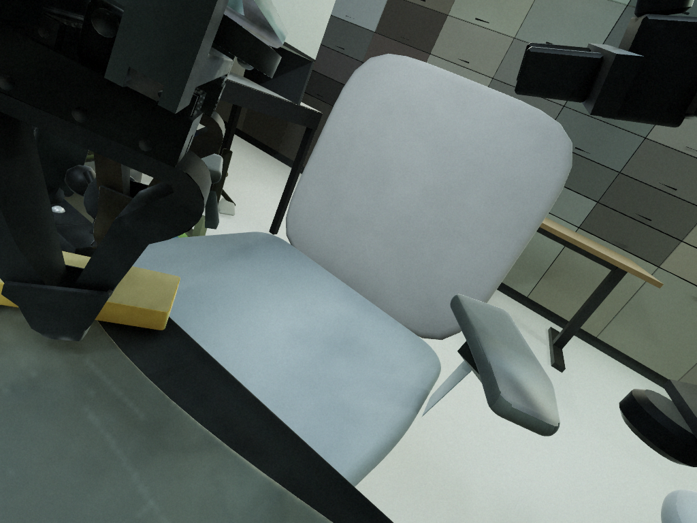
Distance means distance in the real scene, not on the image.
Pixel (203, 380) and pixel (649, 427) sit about 0.300 m from each other.
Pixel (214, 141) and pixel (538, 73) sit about 0.178 m from each other.
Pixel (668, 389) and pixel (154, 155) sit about 0.392 m from each other.
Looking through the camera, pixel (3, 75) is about 0.064 m away.
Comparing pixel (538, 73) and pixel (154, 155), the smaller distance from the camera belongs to pixel (154, 155).
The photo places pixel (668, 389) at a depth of 0.288 m.
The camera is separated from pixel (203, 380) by 0.140 m.
